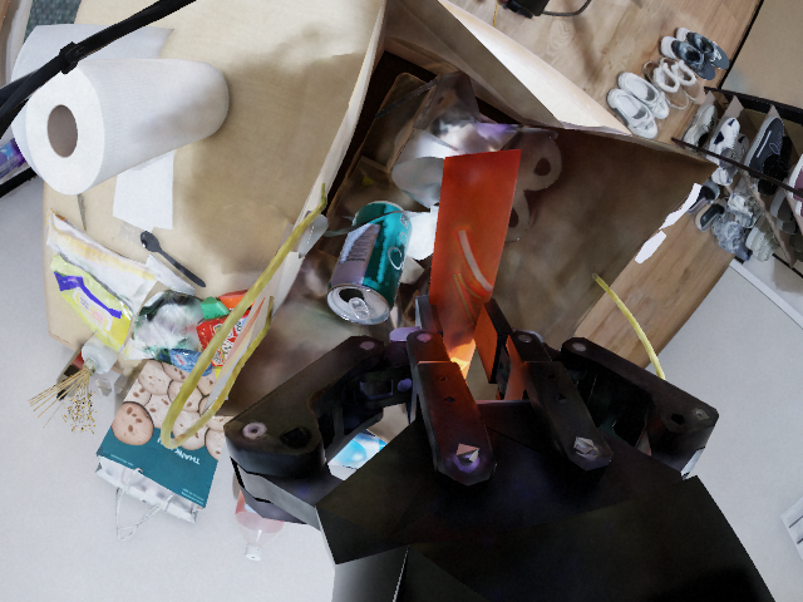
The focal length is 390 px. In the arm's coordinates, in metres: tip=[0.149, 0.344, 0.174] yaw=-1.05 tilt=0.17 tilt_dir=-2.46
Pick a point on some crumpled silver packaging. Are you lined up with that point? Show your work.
Crumpled silver packaging: at (464, 127)
Where the gripper would land: (417, 191)
Offset right in the image ≈ 0.051 m
Offset up in the image ≈ 0.055 m
Image right, in the arm's axes = (cos(yaw), sin(yaw)) = (cos(-1.05), sin(-1.05)) = (0.498, -0.867)
Image up, in the arm's axes = (-sin(yaw), cos(yaw)) = (0.867, 0.498)
Move = offset right × image right + offset up × image up = 0.051 × (0.498, -0.867) + 0.055 × (0.867, 0.498) = (0.073, -0.017) m
New position = tip + move = (0.149, 0.344) + (0.073, -0.017) = (0.222, 0.327) m
Distance to move = √(0.073² + (-0.017)²) = 0.075 m
Lined up (within 0.02 m)? 0.075 ≥ 0.02, so no
